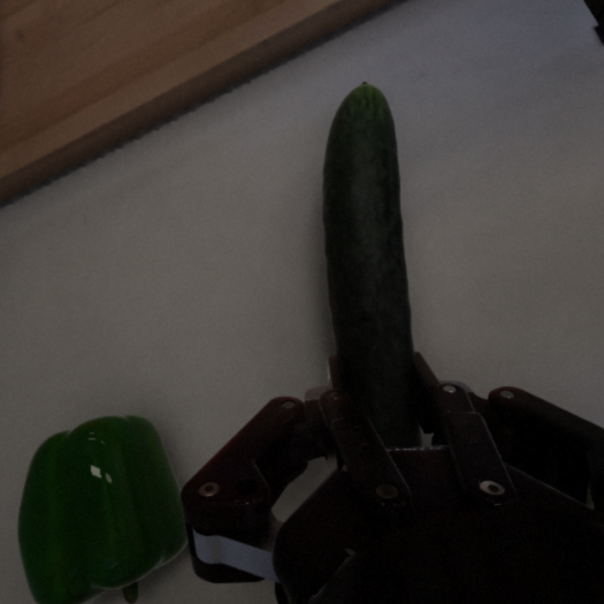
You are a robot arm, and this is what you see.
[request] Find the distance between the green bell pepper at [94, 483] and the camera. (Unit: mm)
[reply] 193 millimetres
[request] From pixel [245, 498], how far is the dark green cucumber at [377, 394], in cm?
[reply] 8.9 centimetres
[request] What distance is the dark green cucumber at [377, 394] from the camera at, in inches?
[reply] 7.3 inches
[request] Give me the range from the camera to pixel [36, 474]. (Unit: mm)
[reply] 198 millimetres
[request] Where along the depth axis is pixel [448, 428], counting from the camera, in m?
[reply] 0.132 metres
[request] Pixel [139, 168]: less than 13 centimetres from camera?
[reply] No
